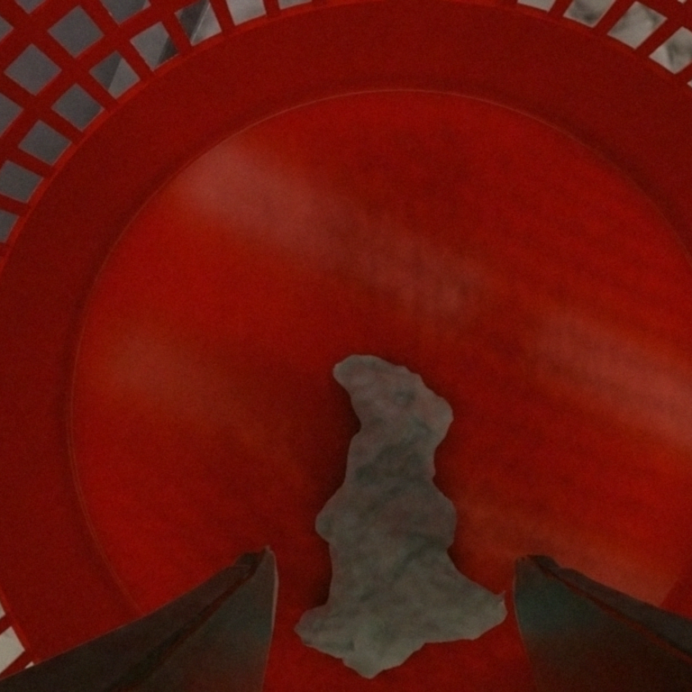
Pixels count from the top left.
**Question:** Relative move from jaws to the spot at column 347, row 111? Report lengths in cm. Reply in plain English.
**Answer:** In the tool frame, the spot at column 347, row 111 is offset from the fingertips by 1.2 cm left, 7.3 cm up and 6.6 cm forward.

**Question:** Must the end effector translate rightward to align with the spot at column 314, row 324? True or false?
**Answer:** False

**Question:** By how much should the gripper move forward to bring its tips level with the spot at column 314, row 324? Report lengths in cm. Reply in plain English.
**Answer:** Measured along the approach axis, the fingertips are short of the spot at column 314, row 324 by 4.5 cm.

